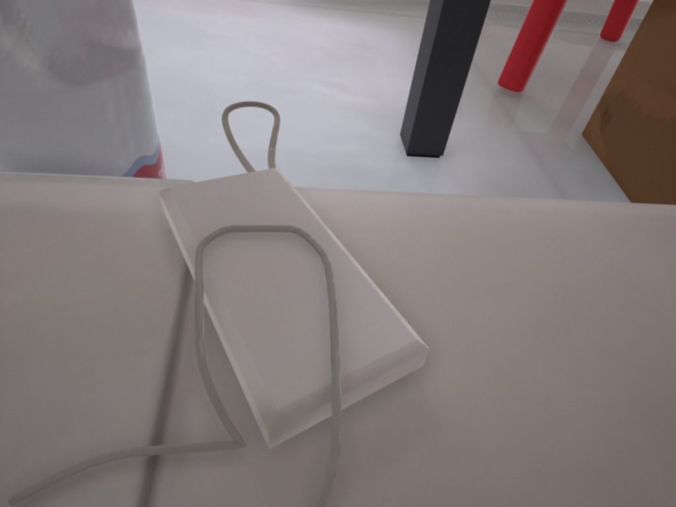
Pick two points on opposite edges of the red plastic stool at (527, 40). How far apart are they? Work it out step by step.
True size ≈ 4.3 cm
Edge pixels: (517, 35), (544, 48)
Size in pixels = √((544 − 517)² + (48 − 35)²) = 30 px
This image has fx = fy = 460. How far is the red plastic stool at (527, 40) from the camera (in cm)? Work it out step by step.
Distance = focal length × true size ÷ size in pixels = 460 × 4.3 ÷ 30 = 65.9 cm
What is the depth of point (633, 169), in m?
0.523
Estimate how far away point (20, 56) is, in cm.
21.6
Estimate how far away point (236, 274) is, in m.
0.178
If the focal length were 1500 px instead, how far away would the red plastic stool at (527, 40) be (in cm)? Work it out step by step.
Distance = focal length × true size ÷ size in pixels = 1500 × 4.3 ÷ 30 = 215.0 cm
